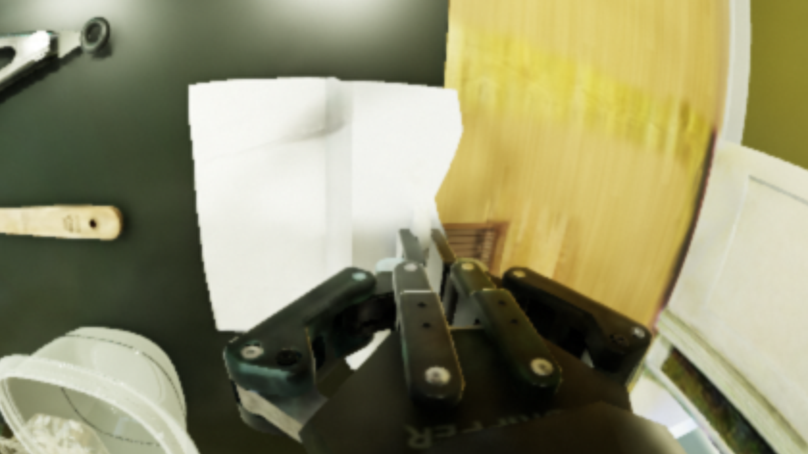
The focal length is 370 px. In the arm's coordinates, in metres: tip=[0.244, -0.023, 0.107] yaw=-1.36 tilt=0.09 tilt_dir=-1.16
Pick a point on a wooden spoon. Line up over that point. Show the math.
Wooden spoon: pixel (47, 216)
Going straight down, the gripper lands at: (393, 210)
Error right in the image: about -0.239 m
Error up in the image: about 0.013 m
Image right, in the arm's axes = (cos(yaw), sin(yaw)) = (cos(-1.36), sin(-1.36)) = (0.209, -0.978)
Image up, in the arm's axes = (-sin(yaw), cos(yaw)) = (0.978, 0.209)
Move = error right * image right + error up * image up = -0.239 * (0.209, -0.978) + 0.013 * (0.978, 0.209) = (-0.037, 0.236) m
Target = tip + move = (0.244, -0.023) + (-0.037, 0.236) = (0.207, 0.213) m
Distance to move = sqrt((-0.037)^2 + 0.236^2) = 0.239 m
Already lined up (within 0.02 m)? 0.239 >= 0.02, so no
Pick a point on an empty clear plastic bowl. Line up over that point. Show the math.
Empty clear plastic bowl: pixel (99, 424)
Going straight down, the gripper lands at: (393, 210)
Error right in the image: about -0.266 m
Error up in the image: about -0.184 m
Image right, in the arm's axes = (cos(yaw), sin(yaw)) = (cos(-1.36), sin(-1.36)) = (0.209, -0.978)
Image up, in the arm's axes = (-sin(yaw), cos(yaw)) = (0.978, 0.209)
Move = error right * image right + error up * image up = -0.266 * (0.209, -0.978) + (-0.184) * (0.978, 0.209) = (-0.236, 0.222) m
Target = tip + move = (0.244, -0.023) + (-0.236, 0.222) = (0.008, 0.199) m
Distance to move = sqrt((-0.236)^2 + 0.222^2) = 0.324 m
Already lined up (within 0.02 m)? 0.324 >= 0.02, so no
